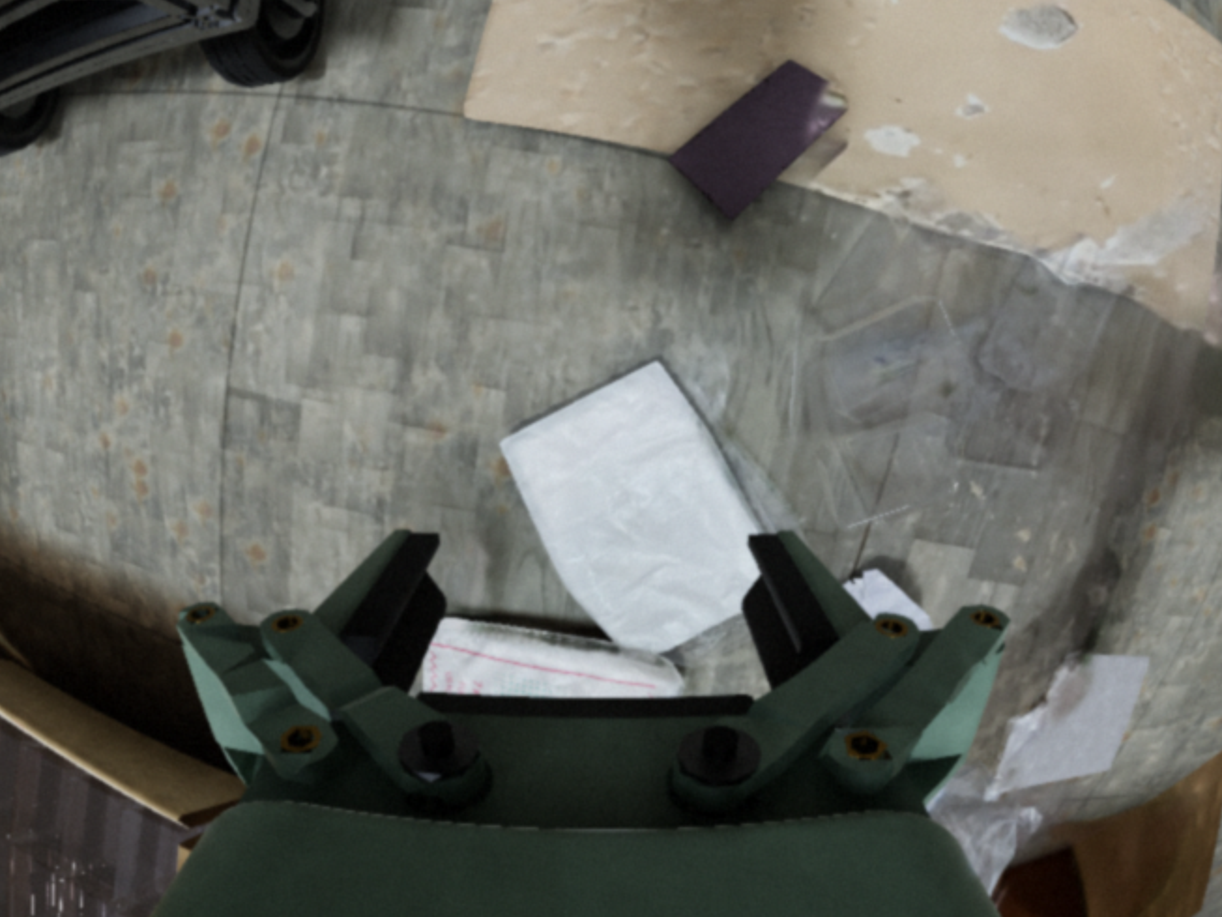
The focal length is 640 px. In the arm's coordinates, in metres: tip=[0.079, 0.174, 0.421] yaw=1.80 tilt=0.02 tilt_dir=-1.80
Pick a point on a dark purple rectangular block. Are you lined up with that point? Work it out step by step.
Dark purple rectangular block: at (753, 133)
Going straight down, the gripper lands at: (609, 364)
Error right in the image ≈ 0.113 m
Error up in the image ≈ 0.192 m
Image right, in the arm's axes = (cos(yaw), sin(yaw)) = (cos(1.80), sin(1.80)) = (-0.227, 0.974)
Image up, in the arm's axes = (-sin(yaw), cos(yaw)) = (-0.974, -0.227)
Move = error right × image right + error up × image up = 0.113 × (-0.227, 0.974) + 0.192 × (-0.974, -0.227) = (-0.213, 0.066) m
Goal = tip + move = (0.079, 0.174) + (-0.213, 0.066) = (-0.134, 0.240) m
Distance to move = √((-0.213)² + 0.066²) = 0.223 m
Lined up (within 0.02 m)? 0.223 ≥ 0.02, so no
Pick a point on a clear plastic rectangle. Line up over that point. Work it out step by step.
Clear plastic rectangle: at (878, 470)
Going straight down, the gripper lands at: (609, 364)
Error right in the image ≈ 0.226 m
Error up in the image ≈ -0.077 m
Image right, in the arm's axes = (cos(yaw), sin(yaw)) = (cos(1.80), sin(1.80)) = (-0.227, 0.974)
Image up, in the arm's axes = (-sin(yaw), cos(yaw)) = (-0.974, -0.227)
Move = error right × image right + error up × image up = 0.226 × (-0.227, 0.974) + (-0.077) × (-0.974, -0.227) = (0.024, 0.238) m
Goal = tip + move = (0.079, 0.174) + (0.024, 0.238) = (0.103, 0.412) m
Distance to move = √(0.024² + 0.238²) = 0.239 m
Lined up before moving (within 0.02 m)? 0.239 ≥ 0.02, so no
